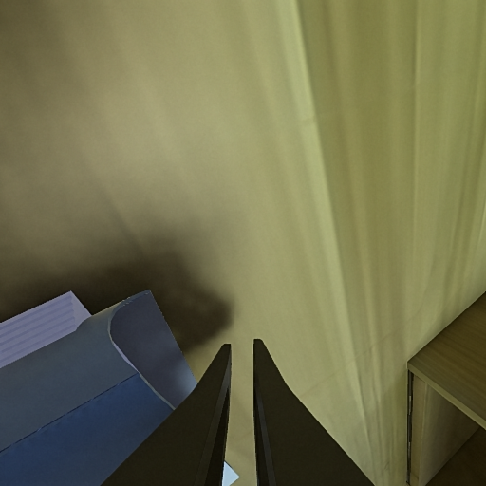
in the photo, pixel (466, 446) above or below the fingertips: below
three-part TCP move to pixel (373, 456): right by 140 mm, down by 243 mm, forward by 97 mm
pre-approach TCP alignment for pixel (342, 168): right by 45 mm, up by 68 mm
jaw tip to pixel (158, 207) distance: 67 mm
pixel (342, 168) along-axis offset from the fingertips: 45 mm
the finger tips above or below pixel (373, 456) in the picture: above
